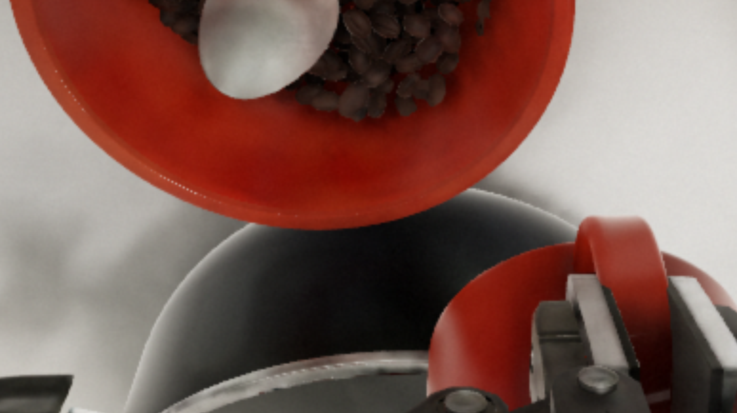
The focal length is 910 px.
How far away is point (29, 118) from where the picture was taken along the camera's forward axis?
370mm

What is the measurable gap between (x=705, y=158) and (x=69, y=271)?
28.2 cm

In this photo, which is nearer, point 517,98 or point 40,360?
point 517,98

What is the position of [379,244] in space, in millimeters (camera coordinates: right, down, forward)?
(4, 13, 326)

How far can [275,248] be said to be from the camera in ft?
1.122

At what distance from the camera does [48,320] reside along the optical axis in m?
0.448

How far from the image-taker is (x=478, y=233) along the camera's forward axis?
332 mm

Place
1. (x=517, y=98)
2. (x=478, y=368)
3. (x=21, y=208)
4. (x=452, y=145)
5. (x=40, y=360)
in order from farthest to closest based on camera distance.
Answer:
(x=40, y=360), (x=21, y=208), (x=452, y=145), (x=517, y=98), (x=478, y=368)

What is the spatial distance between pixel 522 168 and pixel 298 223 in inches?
4.10

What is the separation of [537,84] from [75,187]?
0.209m

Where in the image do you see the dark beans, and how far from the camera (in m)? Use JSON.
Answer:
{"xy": [446, 39], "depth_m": 0.306}

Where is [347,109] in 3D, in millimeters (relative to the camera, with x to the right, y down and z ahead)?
(-7, -34, 325)

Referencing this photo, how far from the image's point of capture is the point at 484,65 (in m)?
0.306

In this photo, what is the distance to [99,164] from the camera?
1.258ft

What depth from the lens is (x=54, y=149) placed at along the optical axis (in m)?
0.380

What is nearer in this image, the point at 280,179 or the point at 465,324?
the point at 465,324

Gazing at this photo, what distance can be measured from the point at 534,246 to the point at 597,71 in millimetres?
71

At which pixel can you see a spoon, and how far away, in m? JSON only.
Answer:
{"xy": [296, 25], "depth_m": 0.313}

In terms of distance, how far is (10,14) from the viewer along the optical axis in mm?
339
